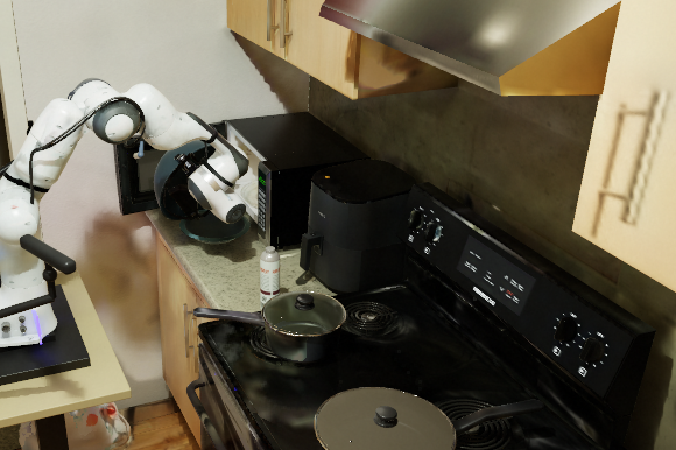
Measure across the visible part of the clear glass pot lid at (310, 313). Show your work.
Actual span ≈ 19.5 cm
Endpoints: (262, 313), (346, 313)
Span in pixels = 346 - 262 = 84 px
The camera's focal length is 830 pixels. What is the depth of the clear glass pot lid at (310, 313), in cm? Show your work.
Distance = focal length · actual span / span in pixels = 830 · 19.5 / 84 = 192.7 cm
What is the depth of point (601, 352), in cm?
158.3
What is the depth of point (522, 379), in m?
1.88
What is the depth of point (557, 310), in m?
1.69
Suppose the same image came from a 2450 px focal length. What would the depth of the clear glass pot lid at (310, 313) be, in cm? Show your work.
Distance = focal length · actual span / span in pixels = 2450 · 19.5 / 84 = 568.8 cm
